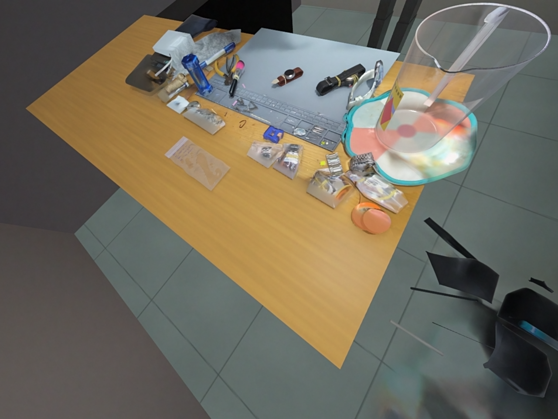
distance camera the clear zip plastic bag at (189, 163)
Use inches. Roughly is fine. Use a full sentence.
The clear zip plastic bag at (189, 163) has a depth from the camera of 14 inches.
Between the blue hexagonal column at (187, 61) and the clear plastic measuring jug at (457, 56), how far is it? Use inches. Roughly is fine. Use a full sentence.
The direct distance between the clear plastic measuring jug at (457, 56) and the blue hexagonal column at (187, 61) works out to 20 inches.
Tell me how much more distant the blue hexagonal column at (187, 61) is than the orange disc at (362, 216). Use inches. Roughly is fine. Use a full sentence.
The range offset of the blue hexagonal column at (187, 61) beyond the orange disc at (362, 216) is 4 inches.
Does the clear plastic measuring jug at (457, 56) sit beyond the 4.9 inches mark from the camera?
Yep.
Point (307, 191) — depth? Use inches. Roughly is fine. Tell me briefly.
The camera's distance to point (307, 191) comes out to 12 inches.
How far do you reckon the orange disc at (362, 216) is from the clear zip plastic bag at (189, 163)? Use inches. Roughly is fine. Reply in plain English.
Straight-line distance, the orange disc at (362, 216) to the clear zip plastic bag at (189, 163): 15 inches.
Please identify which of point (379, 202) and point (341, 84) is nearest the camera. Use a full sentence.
In the depth comparison of point (379, 202) and point (341, 84), the closer one is point (379, 202).
